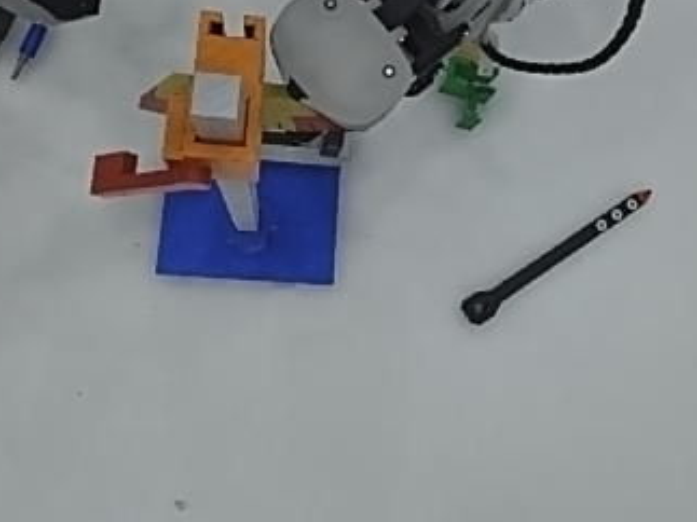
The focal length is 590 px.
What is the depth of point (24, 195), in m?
0.44
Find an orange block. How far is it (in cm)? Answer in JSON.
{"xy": [247, 63], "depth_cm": 20.1}
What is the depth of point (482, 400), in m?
0.45
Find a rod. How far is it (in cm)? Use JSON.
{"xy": [616, 216], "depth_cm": 49.4}
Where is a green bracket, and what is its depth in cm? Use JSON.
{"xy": [471, 121], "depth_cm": 47.4}
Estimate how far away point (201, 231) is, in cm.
44.0
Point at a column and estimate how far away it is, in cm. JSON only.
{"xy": [210, 111], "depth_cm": 17.1}
